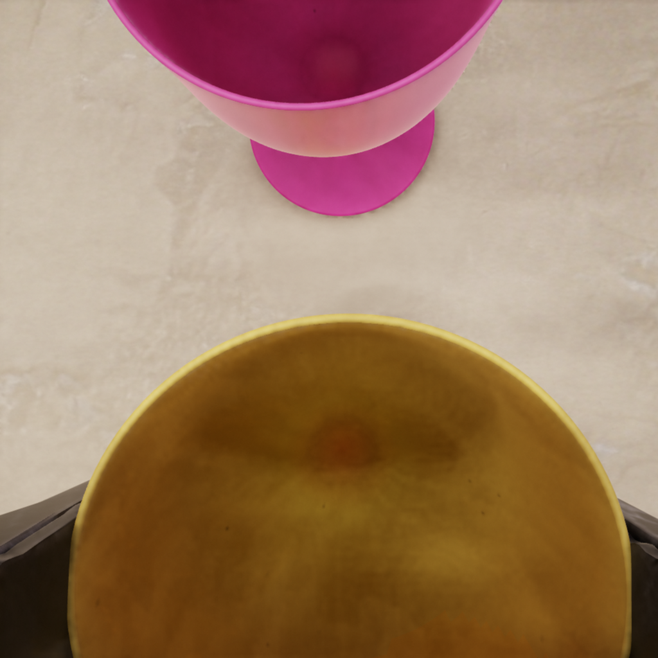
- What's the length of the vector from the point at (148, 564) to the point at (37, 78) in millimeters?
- approximately 238 millimetres
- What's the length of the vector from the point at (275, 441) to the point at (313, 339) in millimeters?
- approximately 45 millimetres
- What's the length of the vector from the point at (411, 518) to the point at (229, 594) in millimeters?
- approximately 53 millimetres
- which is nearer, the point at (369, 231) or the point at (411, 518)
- the point at (411, 518)
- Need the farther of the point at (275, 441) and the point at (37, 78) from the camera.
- the point at (37, 78)
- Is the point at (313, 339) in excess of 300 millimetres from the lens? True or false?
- false
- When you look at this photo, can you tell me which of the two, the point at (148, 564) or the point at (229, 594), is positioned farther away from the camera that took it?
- the point at (229, 594)
